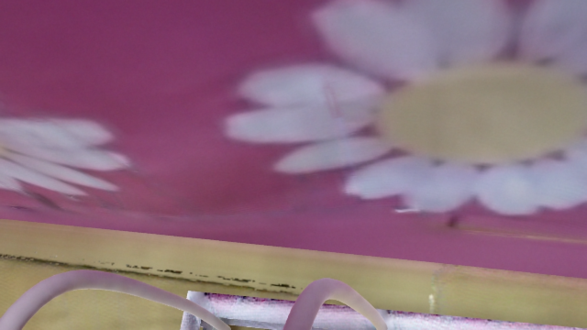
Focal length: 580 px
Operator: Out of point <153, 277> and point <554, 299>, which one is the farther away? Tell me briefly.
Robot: Of point <153, 277> and point <554, 299>, the one farther from the camera is point <153, 277>.
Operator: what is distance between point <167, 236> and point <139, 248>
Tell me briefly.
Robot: The 3D distance between point <167, 236> and point <139, 248> comes to 19 mm.
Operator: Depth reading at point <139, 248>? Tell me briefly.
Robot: From where the picture was taken, point <139, 248> is about 367 mm away.
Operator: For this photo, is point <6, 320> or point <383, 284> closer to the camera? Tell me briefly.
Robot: Comparing point <6, 320> with point <383, 284>, the nearer to the camera is point <6, 320>.
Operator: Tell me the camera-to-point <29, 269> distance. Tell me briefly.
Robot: Point <29, 269> appears at a camera distance of 376 mm.
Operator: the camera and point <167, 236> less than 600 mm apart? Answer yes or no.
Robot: Yes.
